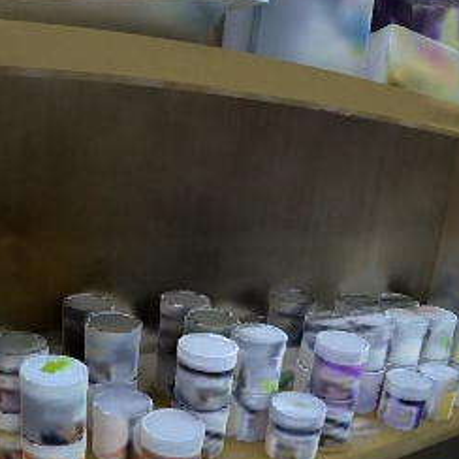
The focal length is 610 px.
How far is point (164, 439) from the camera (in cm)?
47.6
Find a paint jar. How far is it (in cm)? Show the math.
Location: (332, 373)
Edges: (313, 359), (362, 371)
Size in pixels = √((362 - 313)² + (371 - 359)²) = 50 px
Physical size ≈ 4.9 cm
Distance from the camera = focal length × physical size / size in pixels = 610 × 4.9 / 50 = 59.8 cm
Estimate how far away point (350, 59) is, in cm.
46.6
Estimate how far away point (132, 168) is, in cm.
66.2
